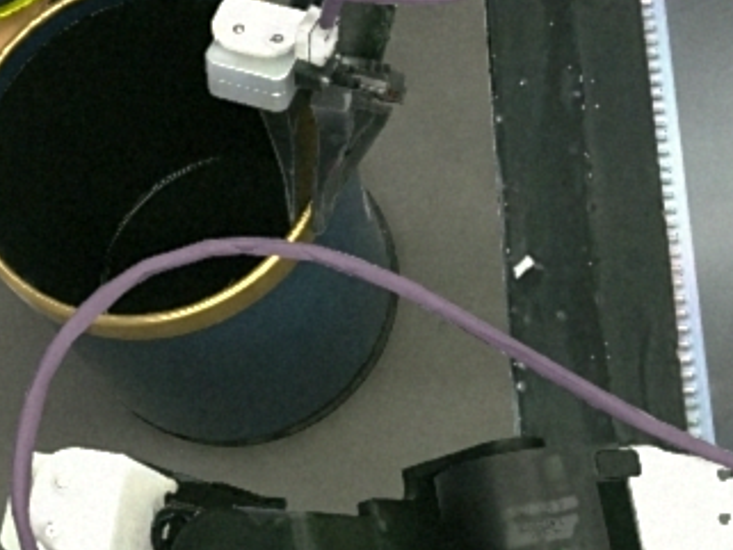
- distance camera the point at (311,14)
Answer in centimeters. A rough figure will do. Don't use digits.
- seventy-seven centimetres
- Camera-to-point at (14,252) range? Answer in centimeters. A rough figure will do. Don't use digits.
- one hundred two centimetres
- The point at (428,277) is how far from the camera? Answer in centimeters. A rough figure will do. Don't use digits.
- one hundred twenty centimetres
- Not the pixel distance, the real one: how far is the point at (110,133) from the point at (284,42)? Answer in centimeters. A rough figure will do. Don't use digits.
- thirty-eight centimetres
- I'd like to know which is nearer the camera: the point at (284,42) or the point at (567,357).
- the point at (284,42)
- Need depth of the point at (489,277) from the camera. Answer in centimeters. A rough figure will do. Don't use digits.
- one hundred twenty centimetres
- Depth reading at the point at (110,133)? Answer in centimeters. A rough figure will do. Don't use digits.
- one hundred fourteen centimetres
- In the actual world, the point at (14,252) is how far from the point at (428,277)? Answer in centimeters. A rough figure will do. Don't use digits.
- thirty-two centimetres
